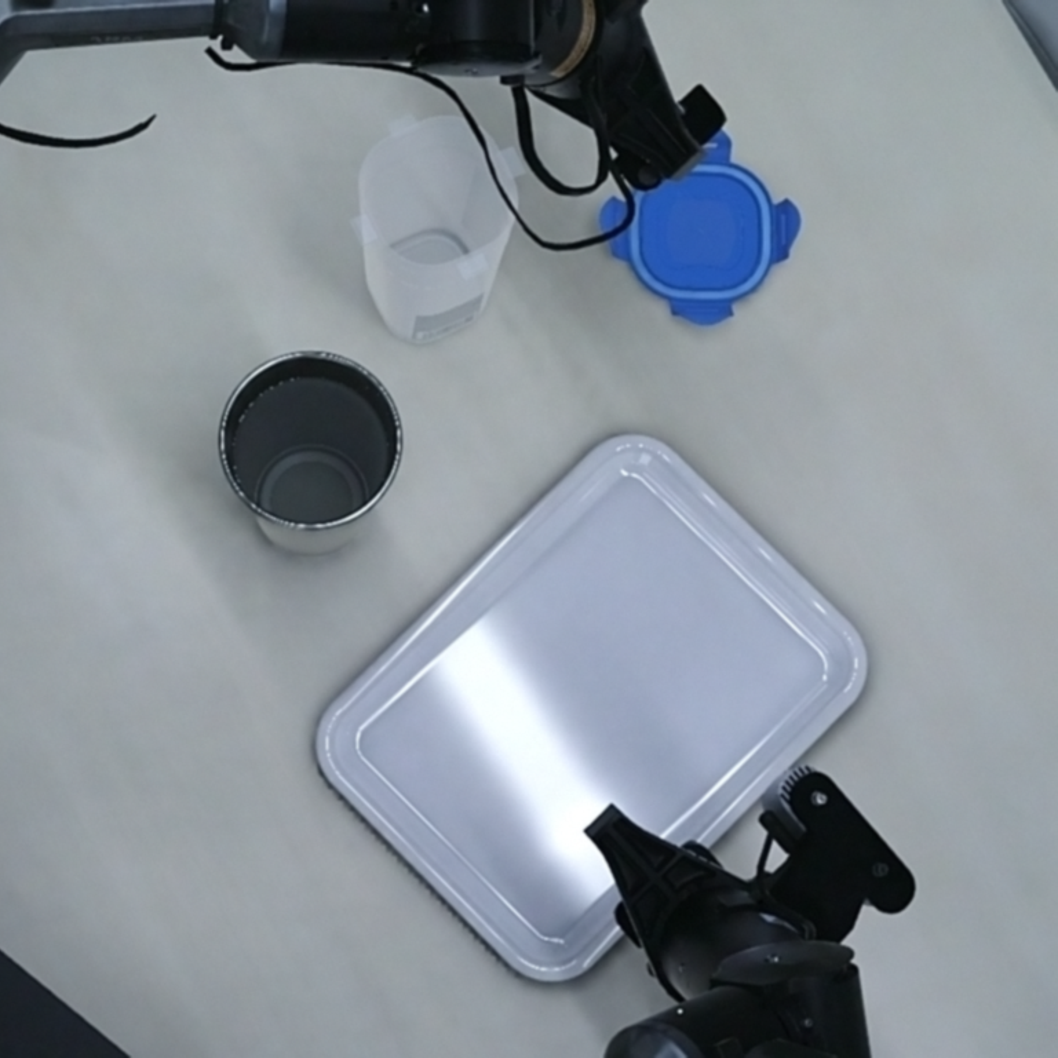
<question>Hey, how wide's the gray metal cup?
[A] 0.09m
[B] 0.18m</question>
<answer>[A] 0.09m</answer>
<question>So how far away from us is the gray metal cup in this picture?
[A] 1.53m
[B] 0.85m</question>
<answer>[A] 1.53m</answer>
